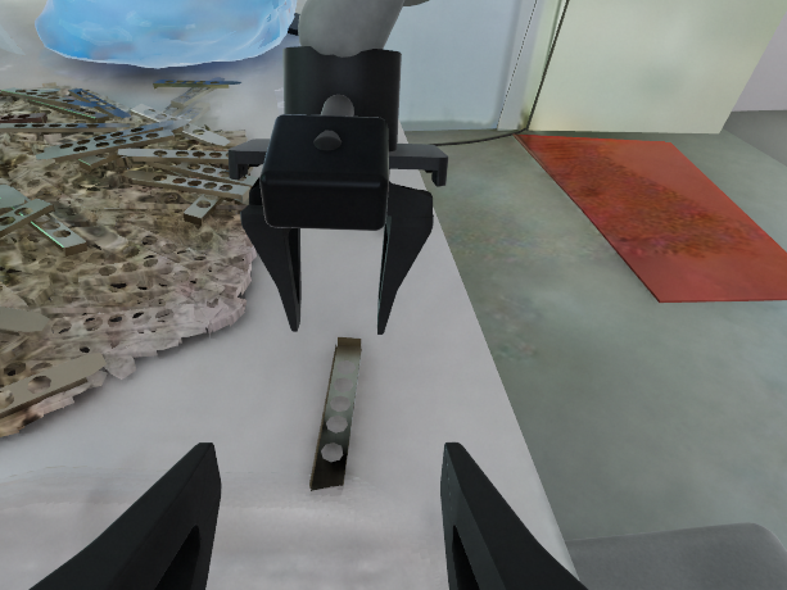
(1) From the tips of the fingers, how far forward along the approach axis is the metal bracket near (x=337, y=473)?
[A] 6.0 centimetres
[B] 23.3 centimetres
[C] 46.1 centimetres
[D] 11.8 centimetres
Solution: D
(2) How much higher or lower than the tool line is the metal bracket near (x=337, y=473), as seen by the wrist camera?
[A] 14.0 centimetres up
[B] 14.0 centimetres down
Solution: B
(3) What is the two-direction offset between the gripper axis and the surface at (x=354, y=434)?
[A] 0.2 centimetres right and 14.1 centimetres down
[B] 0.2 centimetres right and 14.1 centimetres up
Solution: A
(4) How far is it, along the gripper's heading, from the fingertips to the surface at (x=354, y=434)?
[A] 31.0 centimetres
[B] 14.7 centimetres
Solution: B
